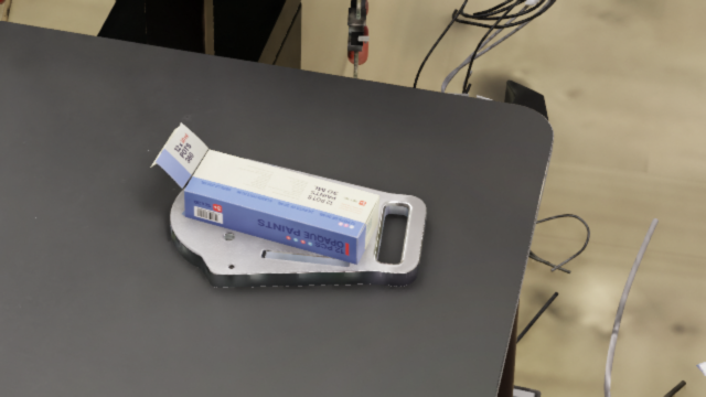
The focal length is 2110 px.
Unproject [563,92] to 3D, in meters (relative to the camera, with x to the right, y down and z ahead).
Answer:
(0.373, -0.189, 3.743)

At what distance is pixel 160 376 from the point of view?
7.264ft

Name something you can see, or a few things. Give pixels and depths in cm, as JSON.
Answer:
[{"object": "silver metal plate", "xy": [256, 263], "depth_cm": 231.0}]

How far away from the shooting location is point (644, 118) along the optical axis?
12.130ft

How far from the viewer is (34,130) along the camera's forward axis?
98.03 inches

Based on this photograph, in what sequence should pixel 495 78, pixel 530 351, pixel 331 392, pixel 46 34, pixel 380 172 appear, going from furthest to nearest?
pixel 495 78 > pixel 530 351 > pixel 46 34 > pixel 380 172 > pixel 331 392

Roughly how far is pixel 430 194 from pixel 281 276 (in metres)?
0.227

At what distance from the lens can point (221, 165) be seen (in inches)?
92.86

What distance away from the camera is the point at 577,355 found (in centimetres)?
328.3

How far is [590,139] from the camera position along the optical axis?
11.985ft

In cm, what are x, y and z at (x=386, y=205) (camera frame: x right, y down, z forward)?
(3.8, 0.8, 238.5)

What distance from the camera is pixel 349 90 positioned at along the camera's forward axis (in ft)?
8.393

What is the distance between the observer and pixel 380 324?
7.471ft

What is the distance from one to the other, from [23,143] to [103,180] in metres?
0.115

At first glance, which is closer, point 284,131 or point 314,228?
point 314,228

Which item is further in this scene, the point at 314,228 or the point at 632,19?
the point at 632,19

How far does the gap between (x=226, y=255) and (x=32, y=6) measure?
5.506 ft

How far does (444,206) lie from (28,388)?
1.731 feet
